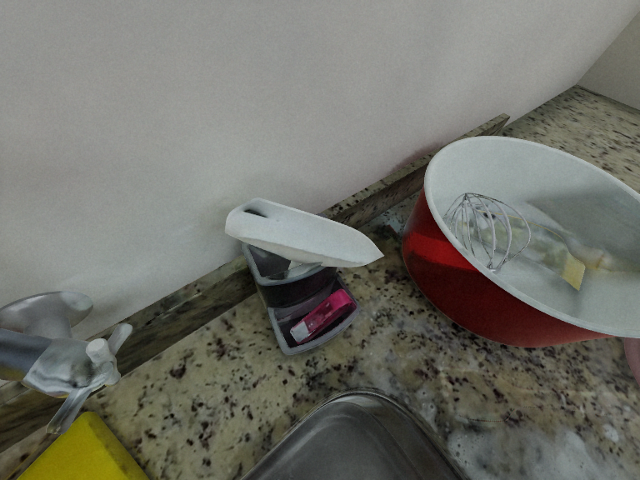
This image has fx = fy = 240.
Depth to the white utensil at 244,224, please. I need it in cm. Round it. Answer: 17
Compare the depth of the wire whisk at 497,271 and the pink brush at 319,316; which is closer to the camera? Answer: pink brush
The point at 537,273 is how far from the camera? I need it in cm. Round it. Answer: 41
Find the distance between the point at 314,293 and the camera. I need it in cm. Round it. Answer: 29
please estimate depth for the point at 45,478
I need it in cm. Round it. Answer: 21
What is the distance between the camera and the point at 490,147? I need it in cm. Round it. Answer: 40
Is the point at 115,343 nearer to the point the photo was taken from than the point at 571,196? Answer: Yes
